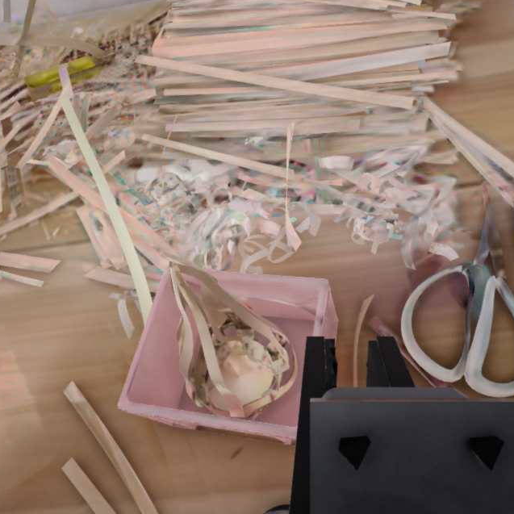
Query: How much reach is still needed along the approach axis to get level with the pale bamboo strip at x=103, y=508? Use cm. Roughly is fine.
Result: 7cm
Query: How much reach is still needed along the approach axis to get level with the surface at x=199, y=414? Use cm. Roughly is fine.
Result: 5cm
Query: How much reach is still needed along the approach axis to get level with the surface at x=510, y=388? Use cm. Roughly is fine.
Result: 8cm
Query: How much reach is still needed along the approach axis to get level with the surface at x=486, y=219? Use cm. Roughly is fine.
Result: 18cm
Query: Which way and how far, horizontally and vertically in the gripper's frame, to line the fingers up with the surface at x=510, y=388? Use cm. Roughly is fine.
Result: right by 11cm / down by 7cm
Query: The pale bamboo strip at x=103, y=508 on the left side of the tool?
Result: yes
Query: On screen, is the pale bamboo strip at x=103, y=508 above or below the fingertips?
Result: below
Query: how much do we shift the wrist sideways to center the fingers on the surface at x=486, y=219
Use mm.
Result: right by 121mm
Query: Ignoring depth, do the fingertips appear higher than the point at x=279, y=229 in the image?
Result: no
